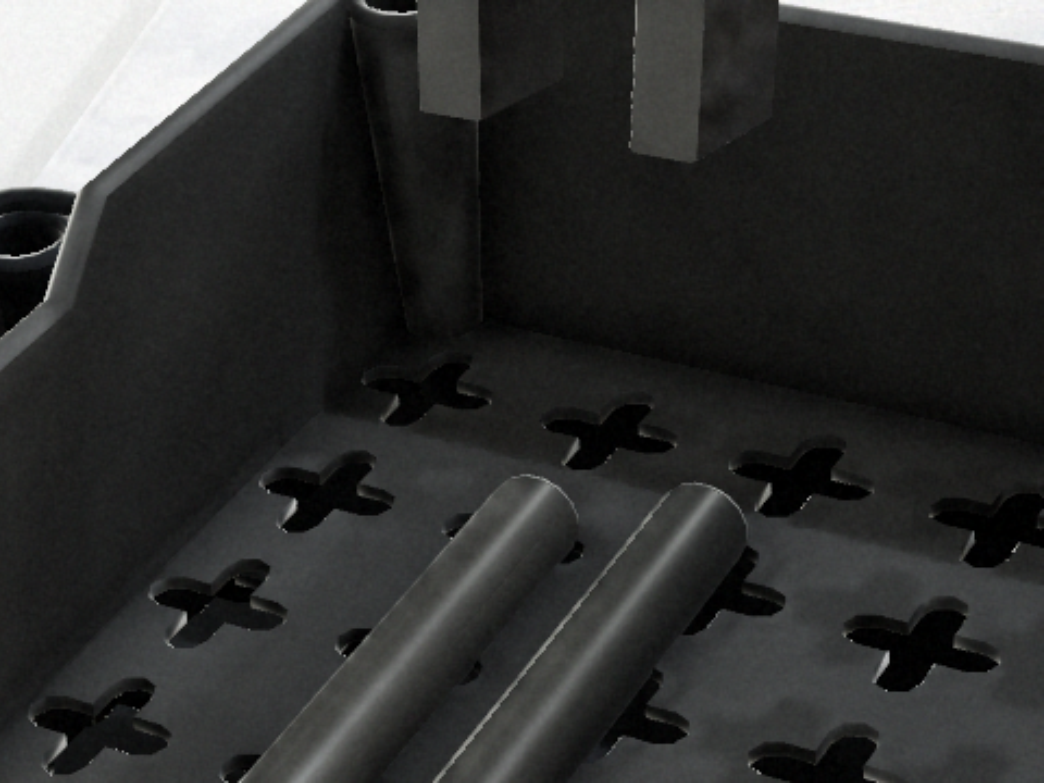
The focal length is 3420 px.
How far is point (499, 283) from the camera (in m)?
0.470
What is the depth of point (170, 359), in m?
0.427
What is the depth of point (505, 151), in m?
0.459
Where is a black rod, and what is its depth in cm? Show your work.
Pixel: (607, 647)
Edge pixels: (561, 623), (641, 687)
Span in the image = √((641 − 561)² + (687 − 623)²) = 102 px
True span ≈ 1.2 cm
Depth = focal length × true span / span in the image = 3420 × 1.2 / 102 = 40.2 cm
